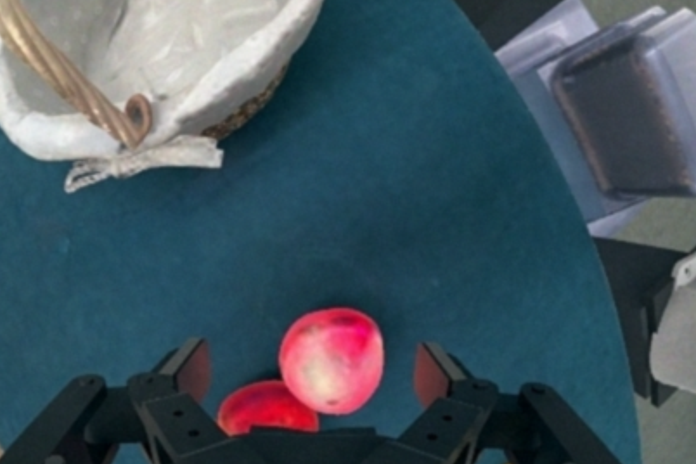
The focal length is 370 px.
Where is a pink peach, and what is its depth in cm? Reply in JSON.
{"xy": [336, 364], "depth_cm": 21.9}
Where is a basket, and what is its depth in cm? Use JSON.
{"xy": [146, 70], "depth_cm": 24.2}
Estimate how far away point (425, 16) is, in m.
0.25
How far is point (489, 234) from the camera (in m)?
0.28
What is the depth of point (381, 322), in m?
0.29
